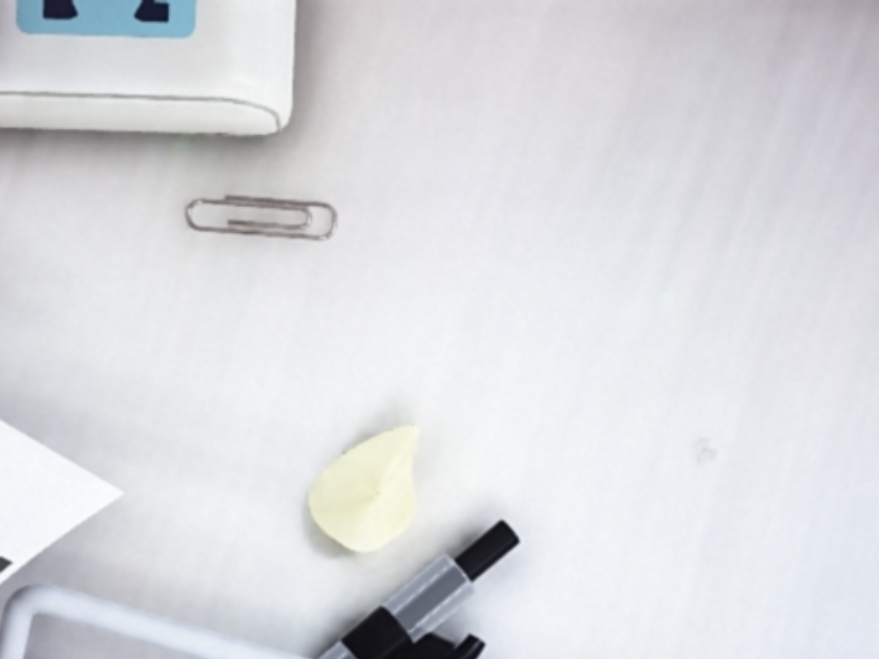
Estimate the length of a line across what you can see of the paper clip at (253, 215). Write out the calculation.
Real size ≈ 3.0 cm
Edge pixels: (186, 210), (336, 222)
Size in pixels = √((336 - 186)² + (222 - 210)²) = 150 px
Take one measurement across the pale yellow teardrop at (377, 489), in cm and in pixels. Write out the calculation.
Real size ≈ 1.9 cm
Edge pixels: (350, 449), (403, 529)
Size in pixels = √((403 - 350)² + (529 - 449)²) = 96 px
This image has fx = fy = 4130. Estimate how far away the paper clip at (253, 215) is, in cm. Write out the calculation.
Distance from the camera = focal length × real size / size in pixels = 4130 × 3.0 / 150 = 82.6 cm
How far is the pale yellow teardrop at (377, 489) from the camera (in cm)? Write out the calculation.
Distance from the camera = focal length × real size / size in pixels = 4130 × 1.9 / 96 = 81.7 cm
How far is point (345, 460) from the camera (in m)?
0.82
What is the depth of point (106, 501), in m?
0.77
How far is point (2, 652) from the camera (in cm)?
77.1
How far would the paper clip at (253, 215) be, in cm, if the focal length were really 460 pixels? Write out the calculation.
Distance from the camera = focal length × real size / size in pixels = 460 × 3.0 / 150 = 9.2 cm
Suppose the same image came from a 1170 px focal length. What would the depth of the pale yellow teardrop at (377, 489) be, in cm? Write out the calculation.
Distance from the camera = focal length × real size / size in pixels = 1170 × 1.9 / 96 = 23.2 cm
